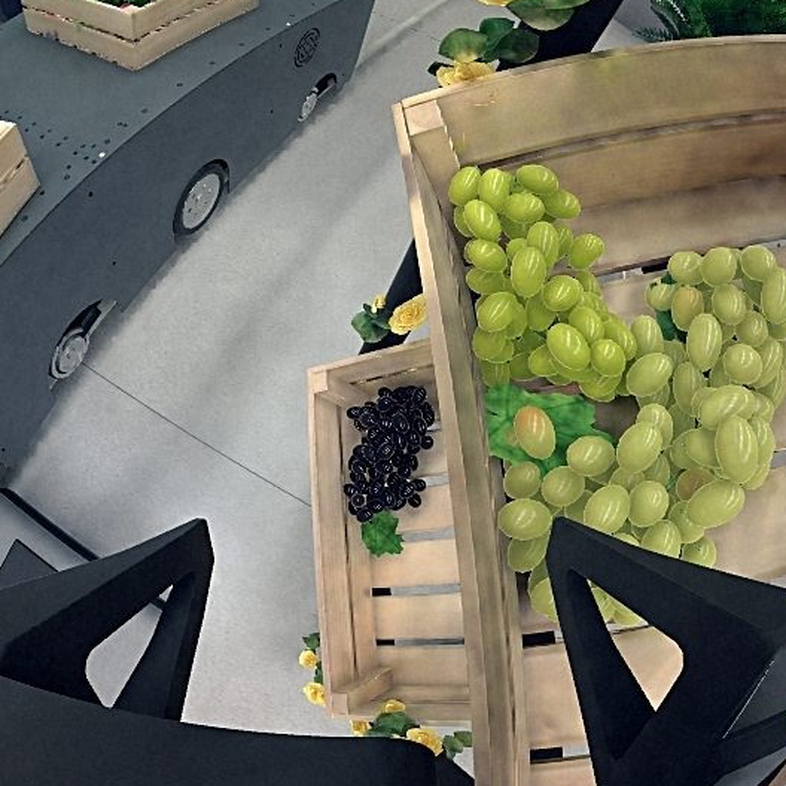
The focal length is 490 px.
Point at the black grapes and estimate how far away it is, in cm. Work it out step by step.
Location: (410, 430)
Edge pixels: (383, 553), (392, 391)
Size in pixels = √((392 − 383)² + (553 − 391)²) = 162 px
Real size ≈ 22.3 cm
Distance = focal length × real size / size in pixels = 490 × 22.3 / 162 = 67.5 cm
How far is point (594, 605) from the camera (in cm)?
10.1
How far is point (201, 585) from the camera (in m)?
0.110
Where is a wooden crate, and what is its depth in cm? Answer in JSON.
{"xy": [170, 14], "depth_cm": 69.7}
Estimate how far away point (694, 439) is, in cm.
18.6
